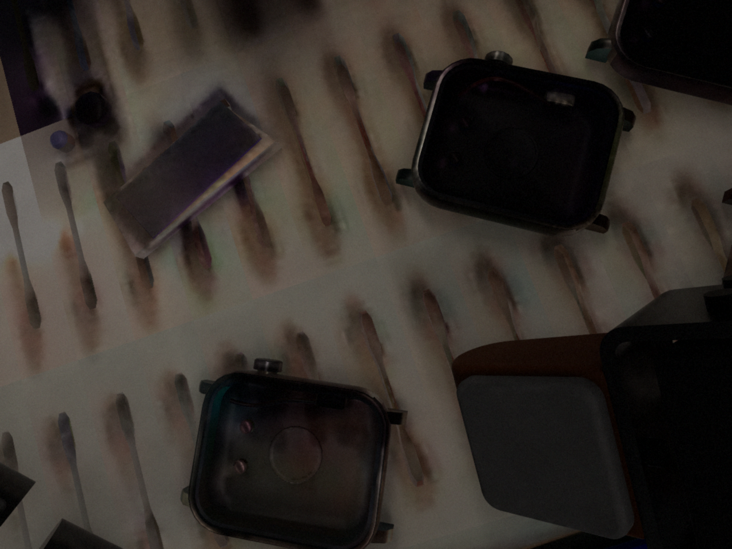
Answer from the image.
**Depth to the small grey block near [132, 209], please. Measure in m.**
0.133

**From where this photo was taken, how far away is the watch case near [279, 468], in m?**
0.123

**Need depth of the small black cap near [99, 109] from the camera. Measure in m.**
0.140

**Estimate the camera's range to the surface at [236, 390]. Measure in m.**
0.126

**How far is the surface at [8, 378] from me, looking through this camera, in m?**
0.137

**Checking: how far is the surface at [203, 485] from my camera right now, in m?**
0.120

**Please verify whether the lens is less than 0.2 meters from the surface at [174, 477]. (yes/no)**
Yes

